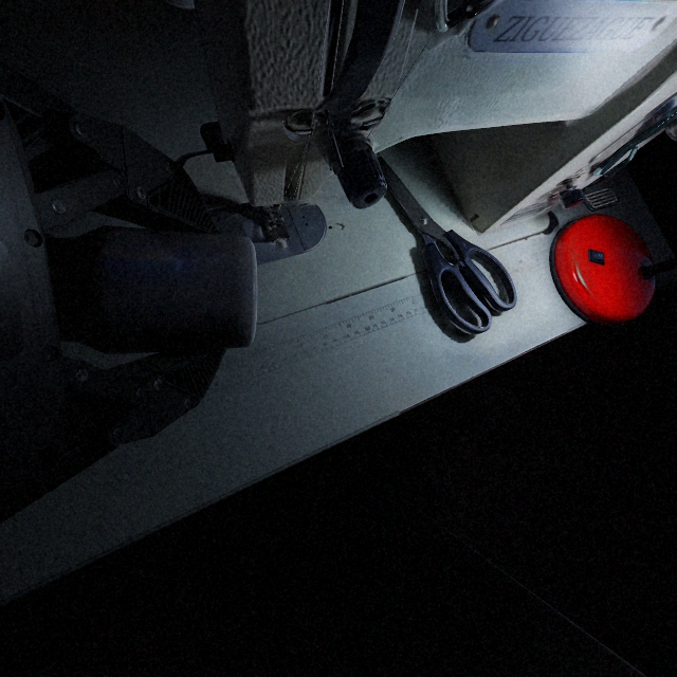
Would you say the end effector should go up or down, in its camera view, to point directly at the dark handled scissors located at (431, 253)?
=> up
Gripper needs to face the red desk lamp located at (596, 292). What's the shift across and up/down, in cm? Count right and up as positive.
=> (+36.9, -0.1)
Right or left: which way to slide the gripper toward the dark handled scissors located at (431, 253)?
=> right
